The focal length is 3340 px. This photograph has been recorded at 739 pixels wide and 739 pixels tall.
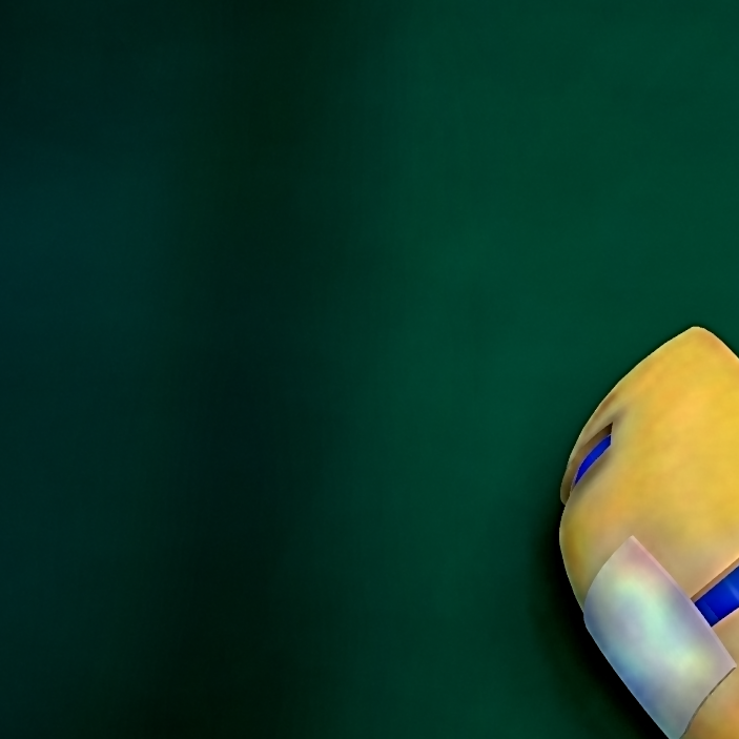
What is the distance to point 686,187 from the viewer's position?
1.776ft

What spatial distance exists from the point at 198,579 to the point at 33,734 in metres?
0.036

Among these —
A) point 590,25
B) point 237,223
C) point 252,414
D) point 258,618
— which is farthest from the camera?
point 590,25

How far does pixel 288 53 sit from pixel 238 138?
26 mm

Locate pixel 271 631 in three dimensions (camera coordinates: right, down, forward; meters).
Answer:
(-0.014, 0.036, 0.465)

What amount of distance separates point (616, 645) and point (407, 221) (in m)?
0.113

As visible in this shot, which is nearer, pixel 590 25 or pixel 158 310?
pixel 158 310

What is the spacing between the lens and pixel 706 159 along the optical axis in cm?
54.7

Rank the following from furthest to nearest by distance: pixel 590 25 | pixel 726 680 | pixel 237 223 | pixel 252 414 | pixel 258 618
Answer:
pixel 590 25 → pixel 237 223 → pixel 252 414 → pixel 258 618 → pixel 726 680

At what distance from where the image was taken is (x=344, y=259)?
0.528m

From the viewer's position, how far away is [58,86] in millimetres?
565

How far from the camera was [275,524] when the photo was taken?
482 mm

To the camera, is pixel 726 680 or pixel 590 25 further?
pixel 590 25

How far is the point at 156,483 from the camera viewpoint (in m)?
0.489

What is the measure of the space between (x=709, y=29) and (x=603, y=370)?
93 mm

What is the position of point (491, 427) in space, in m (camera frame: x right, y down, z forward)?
(0.018, 0.009, 0.497)

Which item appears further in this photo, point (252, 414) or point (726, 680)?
point (252, 414)

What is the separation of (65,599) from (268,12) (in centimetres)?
14.8

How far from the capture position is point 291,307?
0.519 m

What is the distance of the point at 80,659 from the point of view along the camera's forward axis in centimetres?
46.1

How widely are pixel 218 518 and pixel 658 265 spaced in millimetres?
89

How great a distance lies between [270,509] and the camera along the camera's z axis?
0.484m

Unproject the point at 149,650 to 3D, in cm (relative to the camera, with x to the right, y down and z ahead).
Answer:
(-3.0, 3.9, 46.3)
